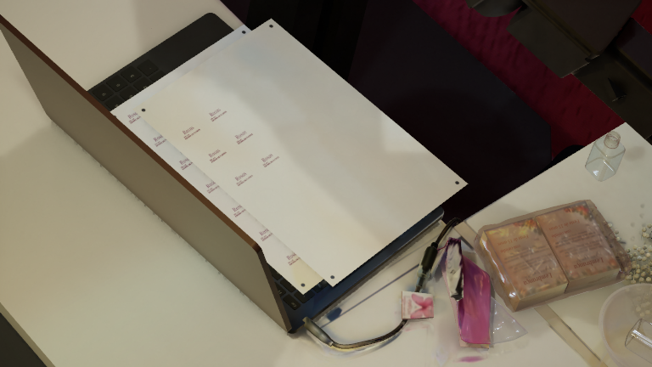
Seen from the camera, the white label sheet at column 368, row 176 lies at a depth of 2.41 m.
Comparing pixel column 401, row 8 and pixel column 584, row 81, the smaller distance from the camera belongs to pixel column 584, row 81.
The power cable at column 318, row 332 has a depth from the camera of 2.28 m.
Between the laptop at column 202, row 223 and the power cable at column 318, row 332, the distance is 0.19 m.
Between pixel column 379, row 83 and pixel column 329, row 245, the one closer to the camera is pixel column 329, row 245.
The laptop at column 202, row 223 appears at a camera distance of 2.17 m.
From where the picture was taken, the purple plastic bag at column 473, row 310 is about 2.31 m away.
